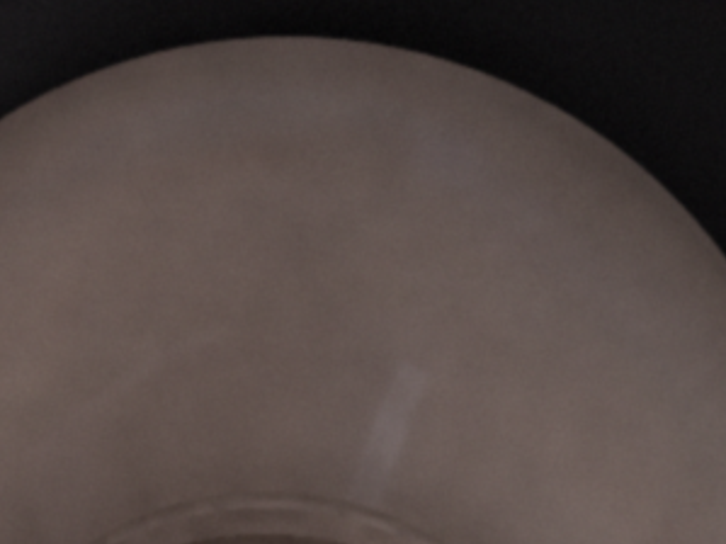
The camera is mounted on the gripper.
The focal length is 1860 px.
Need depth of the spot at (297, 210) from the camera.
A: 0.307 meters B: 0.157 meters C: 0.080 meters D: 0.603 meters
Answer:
B: 0.157 meters
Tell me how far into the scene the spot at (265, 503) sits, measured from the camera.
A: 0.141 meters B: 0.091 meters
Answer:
A: 0.141 meters
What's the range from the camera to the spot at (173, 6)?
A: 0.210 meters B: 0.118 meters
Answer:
A: 0.210 meters
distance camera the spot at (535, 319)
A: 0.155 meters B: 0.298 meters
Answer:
A: 0.155 meters
